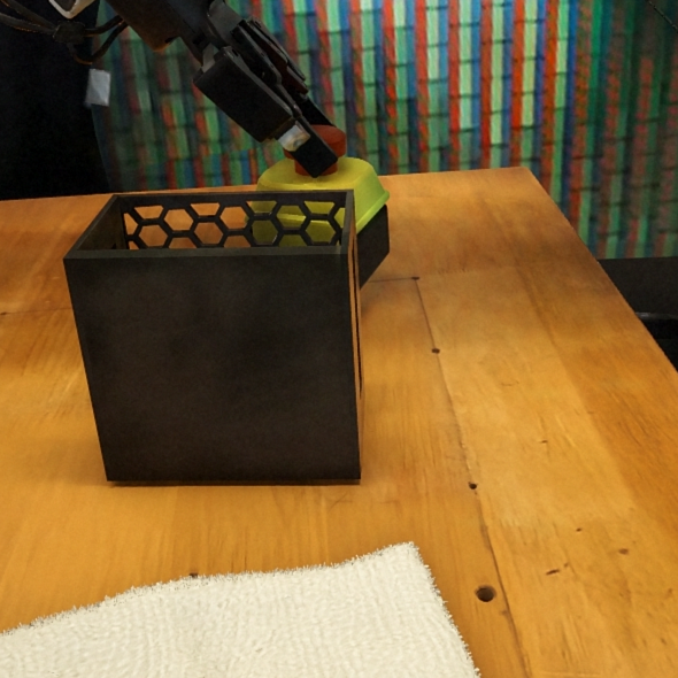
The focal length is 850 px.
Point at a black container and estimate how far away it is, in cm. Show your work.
Position in the image: (277, 384)
Edge pixels: (210, 192), (217, 480)
Size in pixels = sqrt((217 - 210)**2 + (480 - 192)**2) = 288 px
True size ~ 15.2 cm
Depth = focal length * true size / size in pixels = 850 * 15.2 / 288 = 44.9 cm
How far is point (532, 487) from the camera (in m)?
0.44
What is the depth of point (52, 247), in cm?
72.6
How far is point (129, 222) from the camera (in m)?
0.77
